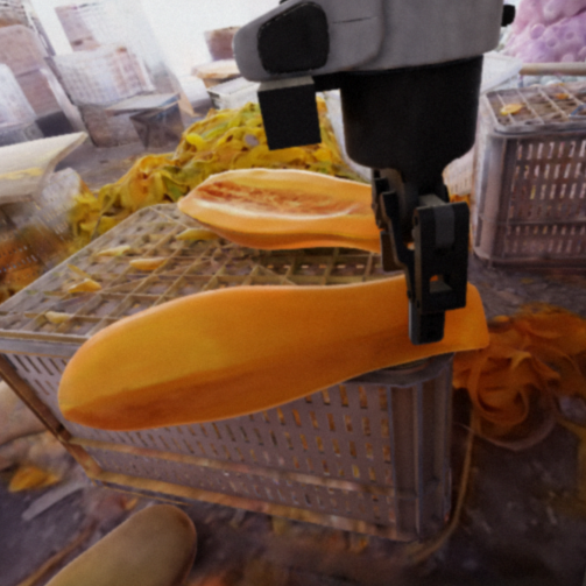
Quick one: the surface at (279, 119) nearer the lens than the orange squash at (354, 331)? (yes/no)
yes
Is the surface at (193, 396) less than 0.5 m away from where the picture was taken? (yes/no)
yes
What's the distance to the surface at (270, 188) from the camera position?
The depth is 0.462 m.
Compare the depth of the surface at (65, 306) and the surface at (295, 4). Which is farther?
That would be the surface at (65, 306).
